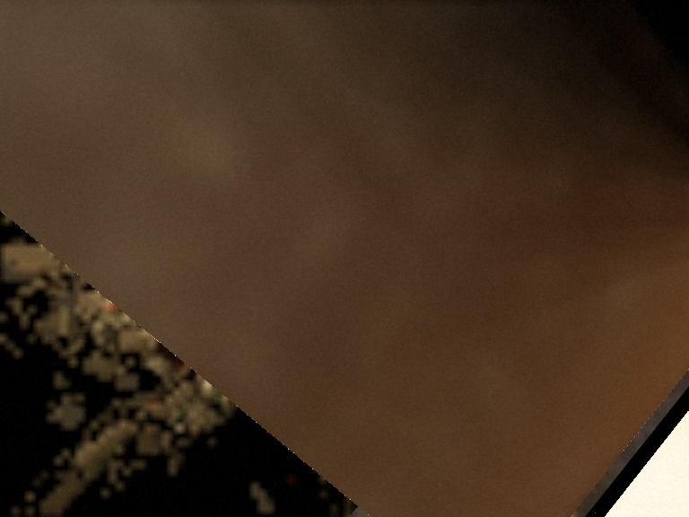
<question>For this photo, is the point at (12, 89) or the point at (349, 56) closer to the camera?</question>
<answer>the point at (12, 89)</answer>
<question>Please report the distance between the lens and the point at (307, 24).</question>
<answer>107.4 cm</answer>
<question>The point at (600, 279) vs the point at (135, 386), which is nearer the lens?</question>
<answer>the point at (600, 279)</answer>
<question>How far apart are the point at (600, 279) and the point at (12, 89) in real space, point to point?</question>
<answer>118.6 cm</answer>
